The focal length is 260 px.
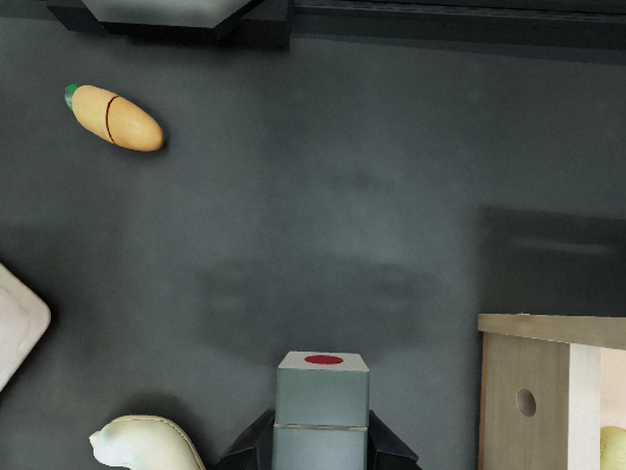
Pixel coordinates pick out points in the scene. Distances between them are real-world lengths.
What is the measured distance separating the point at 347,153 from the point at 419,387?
18.6 centimetres

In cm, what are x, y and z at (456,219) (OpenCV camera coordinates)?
(11.2, -0.7, 20.3)

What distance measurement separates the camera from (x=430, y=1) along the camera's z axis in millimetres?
246

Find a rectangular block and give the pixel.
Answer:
(337, 448)

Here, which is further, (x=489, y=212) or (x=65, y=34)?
(x=65, y=34)

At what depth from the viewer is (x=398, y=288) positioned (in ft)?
0.624

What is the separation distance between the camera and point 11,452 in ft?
0.562

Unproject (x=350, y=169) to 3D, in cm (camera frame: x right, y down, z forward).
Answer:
(3.2, -4.6, 22.1)

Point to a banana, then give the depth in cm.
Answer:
[163, 446], 14.3 cm

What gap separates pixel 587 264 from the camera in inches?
7.36

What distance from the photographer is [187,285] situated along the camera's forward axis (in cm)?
20.0

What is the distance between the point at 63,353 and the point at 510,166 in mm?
369

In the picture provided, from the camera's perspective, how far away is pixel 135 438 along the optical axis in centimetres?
14.4

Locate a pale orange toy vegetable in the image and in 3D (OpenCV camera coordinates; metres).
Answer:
(95, 114), at (-0.148, -0.077, 0.208)

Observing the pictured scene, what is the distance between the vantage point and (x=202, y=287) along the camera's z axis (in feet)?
0.653

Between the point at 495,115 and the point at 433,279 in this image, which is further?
the point at 495,115

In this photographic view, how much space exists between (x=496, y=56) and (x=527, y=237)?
0.508 ft

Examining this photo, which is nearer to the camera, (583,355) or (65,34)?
(583,355)

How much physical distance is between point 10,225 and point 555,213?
425 mm

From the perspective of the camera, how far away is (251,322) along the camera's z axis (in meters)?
0.189
